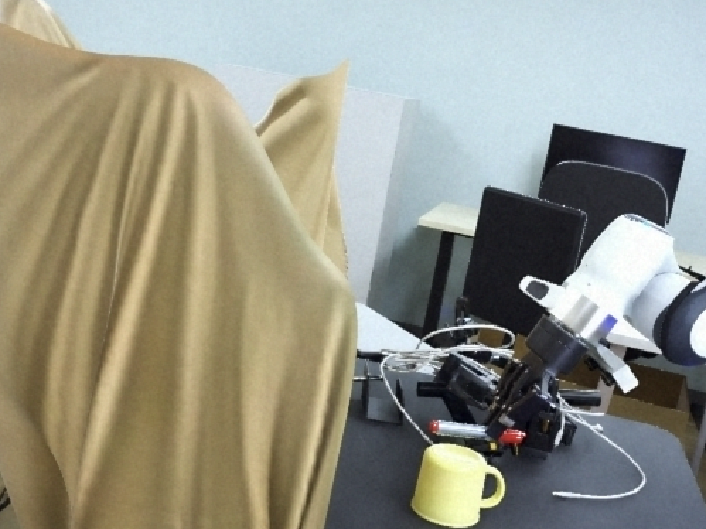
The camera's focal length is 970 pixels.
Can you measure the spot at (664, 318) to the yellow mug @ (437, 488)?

1.2 ft

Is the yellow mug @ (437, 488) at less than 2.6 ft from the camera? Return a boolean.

false

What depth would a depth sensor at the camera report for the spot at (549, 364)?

4.2 ft

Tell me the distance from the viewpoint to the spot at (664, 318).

4.0 ft

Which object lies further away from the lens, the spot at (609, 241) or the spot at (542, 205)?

the spot at (542, 205)

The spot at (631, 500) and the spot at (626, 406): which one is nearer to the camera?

the spot at (631, 500)

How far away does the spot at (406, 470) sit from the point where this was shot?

4.8 ft

